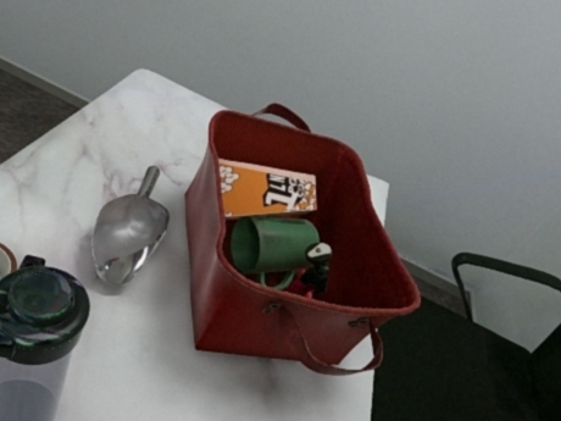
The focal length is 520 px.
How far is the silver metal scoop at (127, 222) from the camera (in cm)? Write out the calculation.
Physical span ≈ 9.8 cm
Edges: (103, 205), (158, 244)
Span in the image = √((158 − 103)² + (244 − 205)²) = 67 px
Distance from the camera = focal length × physical span ÷ span in the image = 520 × 9.8 ÷ 67 = 76.1 cm
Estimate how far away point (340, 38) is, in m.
1.78
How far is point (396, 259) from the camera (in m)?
0.69
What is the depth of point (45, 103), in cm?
220.1
